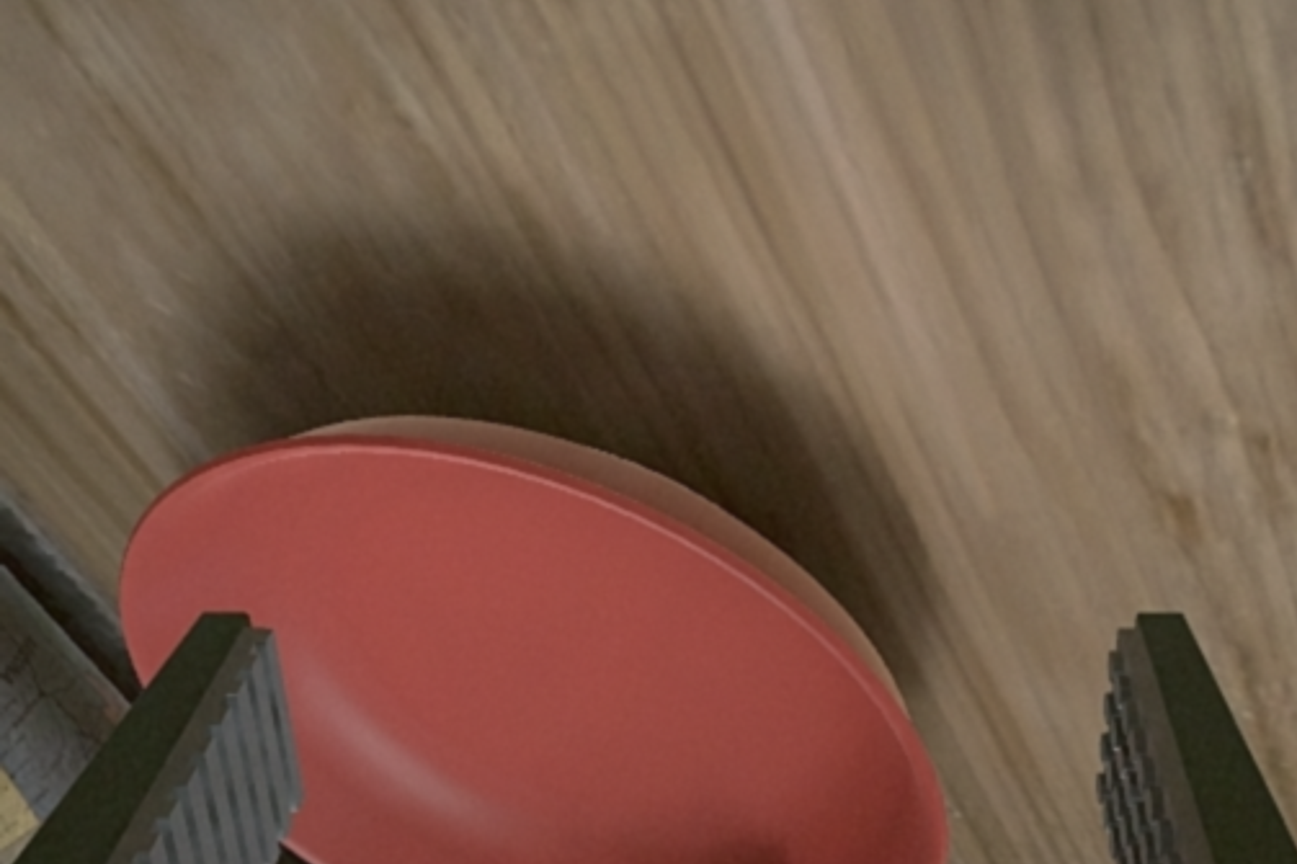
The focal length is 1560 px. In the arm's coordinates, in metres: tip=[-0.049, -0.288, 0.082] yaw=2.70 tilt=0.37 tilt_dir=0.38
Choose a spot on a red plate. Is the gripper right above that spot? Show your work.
Red plate: pixel (449, 648)
Spot straight below the gripper: (908, 140)
Gap right in the picture ≈ -0.092 m
Gap up in the picture ≈ -0.130 m
Picture right, in the arm's axes = (cos(yaw), sin(yaw)) = (cos(2.70), sin(2.70)) = (-0.904, 0.427)
Picture up, in the arm's axes = (-sin(yaw), cos(yaw)) = (-0.427, -0.904)
Move = gap right * picture right + gap up * picture up = -0.092 * (-0.904, 0.427) + (-0.130) * (-0.427, -0.904) = (0.139, 0.078) m
Target = tip + move = (-0.049, -0.288) + (0.139, 0.078) = (0.090, -0.210) m
Length of the move = sqrt(0.139^2 + 0.078^2) = 0.159 m
Lined up (within 0.02 m)? 0.159 >= 0.02, so no
